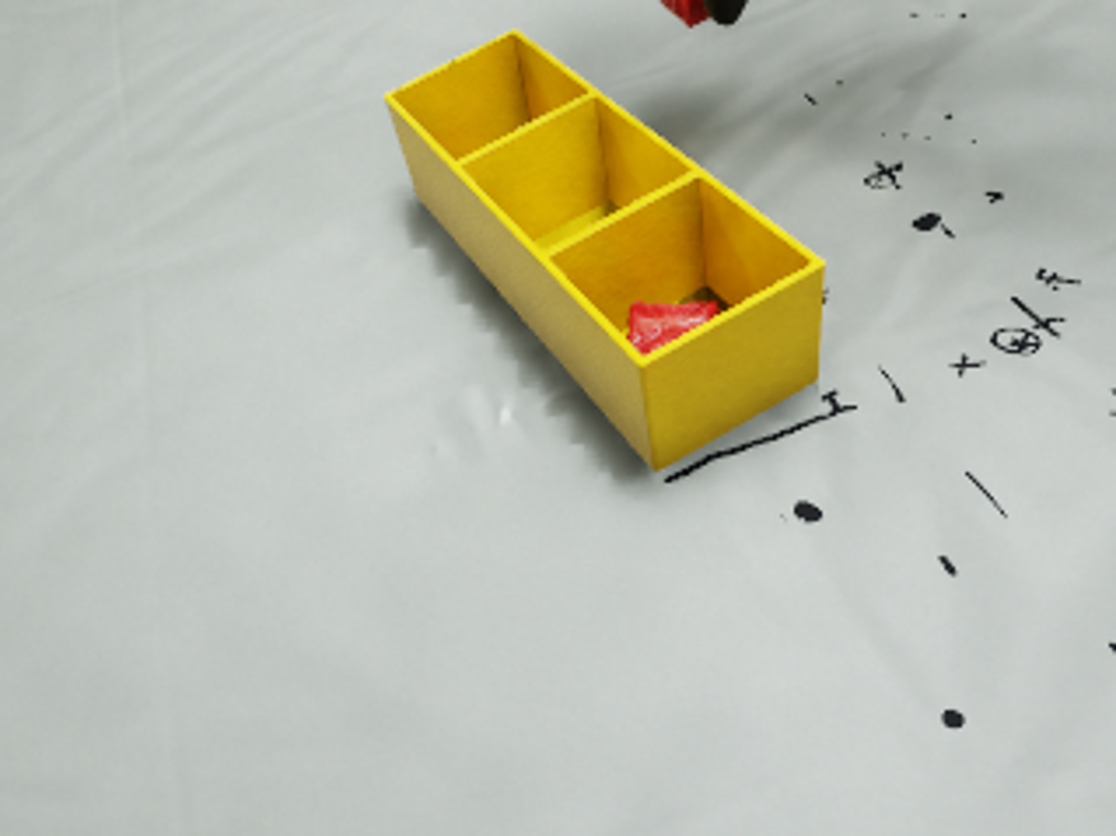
Measured across, the yellow box comes to 62 millimeters.
In this image, the depth of the yellow box is roughly 245 millimeters.
